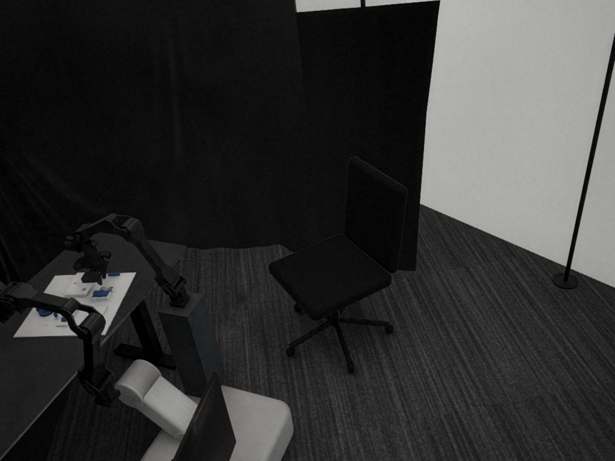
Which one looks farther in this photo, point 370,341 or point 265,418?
point 370,341

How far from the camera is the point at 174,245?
2631 millimetres

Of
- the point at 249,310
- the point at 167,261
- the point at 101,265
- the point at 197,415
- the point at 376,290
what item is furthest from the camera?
the point at 249,310

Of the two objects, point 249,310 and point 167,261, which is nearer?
point 167,261

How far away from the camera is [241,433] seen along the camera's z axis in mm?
2348

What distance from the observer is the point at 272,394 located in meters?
2.782

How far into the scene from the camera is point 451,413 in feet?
8.471

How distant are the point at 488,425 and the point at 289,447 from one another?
907 millimetres

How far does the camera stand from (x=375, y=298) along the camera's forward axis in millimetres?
3289

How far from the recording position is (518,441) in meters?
2.432

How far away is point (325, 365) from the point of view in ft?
9.508

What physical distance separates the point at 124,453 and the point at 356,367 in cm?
119.0

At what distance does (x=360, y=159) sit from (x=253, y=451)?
4.756 ft

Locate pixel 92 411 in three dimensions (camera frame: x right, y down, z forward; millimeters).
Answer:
(-1090, 917, 2807)

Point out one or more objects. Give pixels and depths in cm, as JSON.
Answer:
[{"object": "office chair", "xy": [311, 279], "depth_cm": 275.5}]

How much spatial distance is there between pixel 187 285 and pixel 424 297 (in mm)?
1498

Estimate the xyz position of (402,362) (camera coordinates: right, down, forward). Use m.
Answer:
(0.489, 0.682, 2.866)

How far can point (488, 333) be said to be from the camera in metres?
2.969
